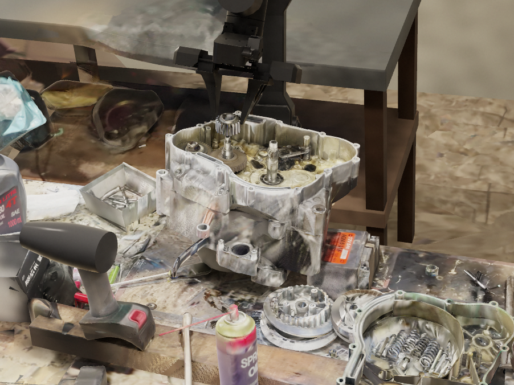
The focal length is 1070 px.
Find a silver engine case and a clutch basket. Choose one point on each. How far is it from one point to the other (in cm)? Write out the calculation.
Silver engine case: pixel (277, 237), depth ≈ 156.4 cm
Clutch basket: pixel (300, 307), depth ≈ 157.9 cm
Difference in the image plane ≈ 10.9 cm
Depth difference = 157.9 - 156.4 = 1.5 cm
Straight-line distance = sqrt(difference in the image plane^2 + depth difference^2) = sqrt(10.9^2 + 1.5^2) = 11.0 cm
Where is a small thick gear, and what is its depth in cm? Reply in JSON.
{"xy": [229, 126], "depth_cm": 158.8}
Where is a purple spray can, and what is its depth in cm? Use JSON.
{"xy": [243, 360], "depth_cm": 134.6}
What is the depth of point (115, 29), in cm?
259.6
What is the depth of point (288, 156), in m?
1.66
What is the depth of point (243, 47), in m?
1.51
